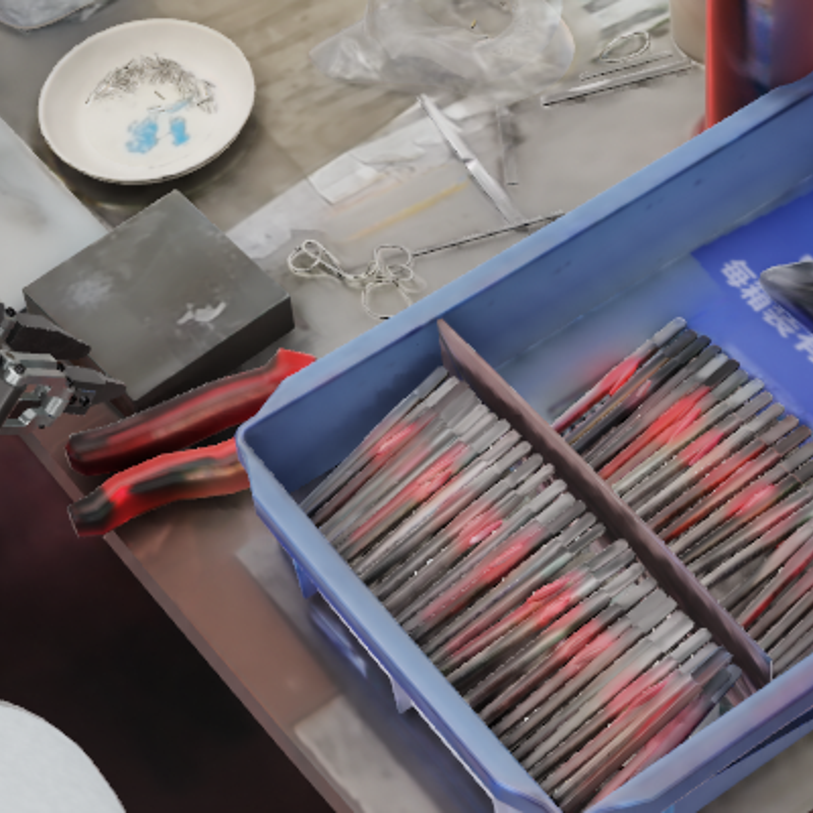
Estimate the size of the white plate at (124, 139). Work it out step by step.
Physical span ≈ 12.2 cm
Opposite edges: (38, 101), (253, 101)
Apparent span = 253 − 38 = 215 px
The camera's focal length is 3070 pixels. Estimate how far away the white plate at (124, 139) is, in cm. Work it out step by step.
Distance from the camera = focal length × physical span / apparent span = 3070 × 12.2 / 215 = 174.2 cm
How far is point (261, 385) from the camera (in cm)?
158.7
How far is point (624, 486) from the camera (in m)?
1.521
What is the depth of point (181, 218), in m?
1.652
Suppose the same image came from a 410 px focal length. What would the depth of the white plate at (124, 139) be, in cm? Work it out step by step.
Distance from the camera = focal length × physical span / apparent span = 410 × 12.2 / 215 = 23.3 cm
